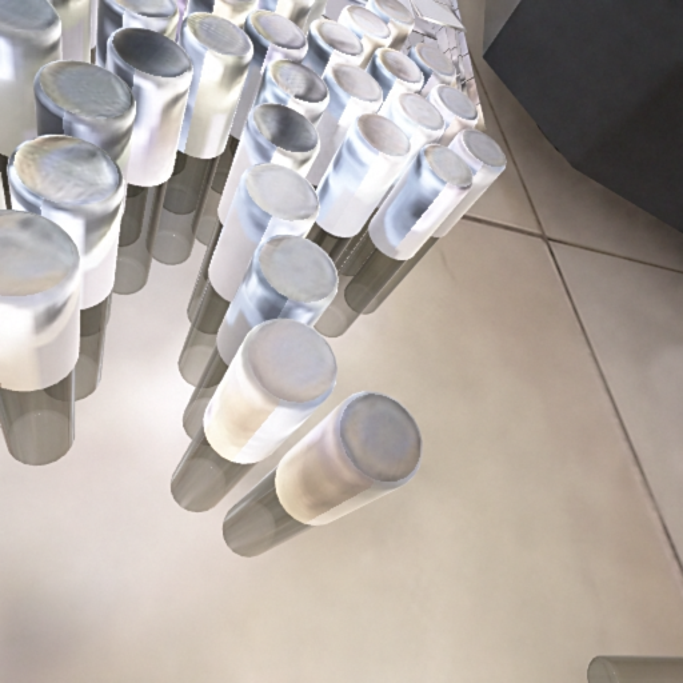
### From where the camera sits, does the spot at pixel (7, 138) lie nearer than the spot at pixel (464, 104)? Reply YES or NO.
YES.

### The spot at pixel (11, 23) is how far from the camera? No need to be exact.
0.09 m.

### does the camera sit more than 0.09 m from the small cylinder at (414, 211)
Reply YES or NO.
YES.

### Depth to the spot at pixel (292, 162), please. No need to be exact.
0.11 m.

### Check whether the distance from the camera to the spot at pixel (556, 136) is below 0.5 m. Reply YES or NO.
YES.

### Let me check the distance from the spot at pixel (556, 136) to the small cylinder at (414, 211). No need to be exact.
0.19 m.

